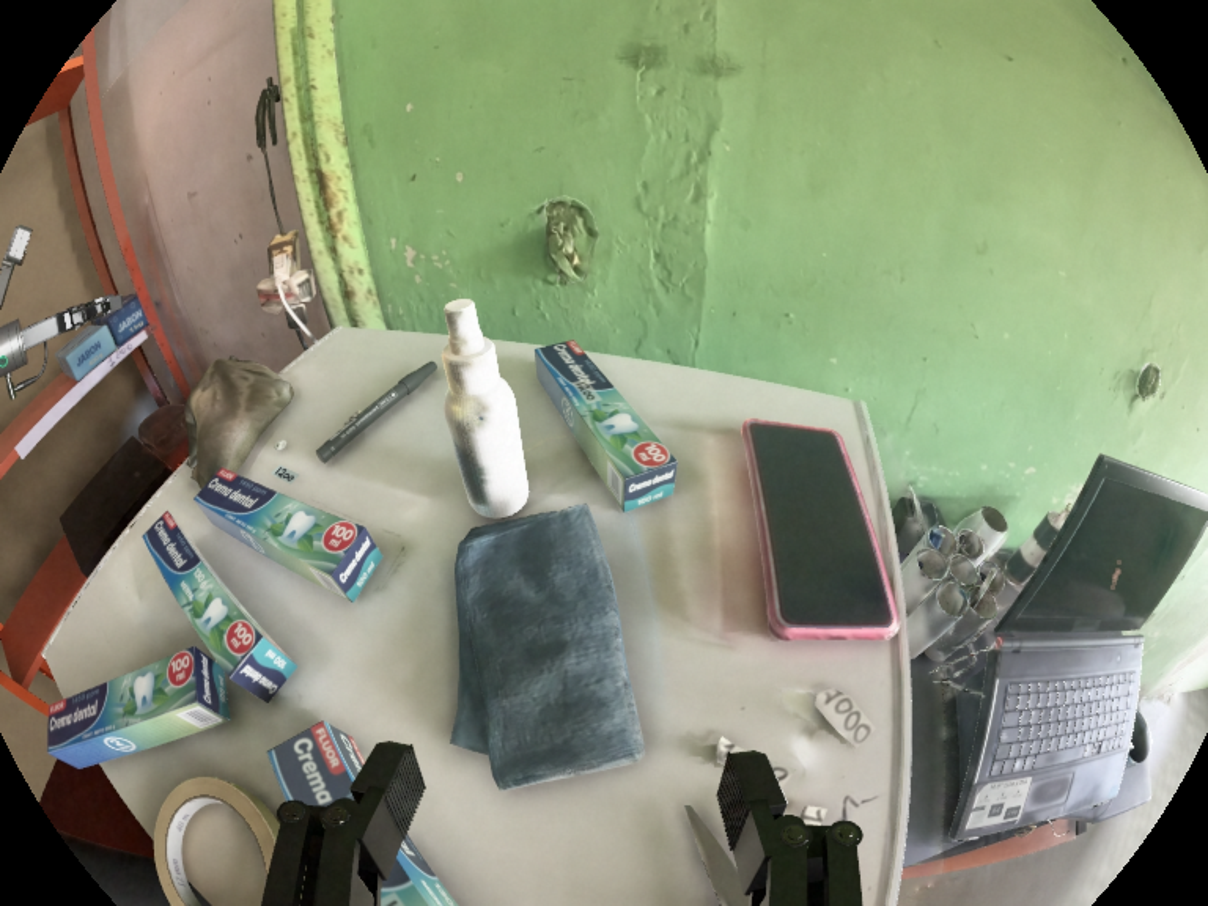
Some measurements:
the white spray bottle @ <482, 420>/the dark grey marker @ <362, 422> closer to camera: white spray bottle
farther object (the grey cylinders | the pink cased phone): grey cylinders
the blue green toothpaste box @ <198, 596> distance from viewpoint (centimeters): 19.7
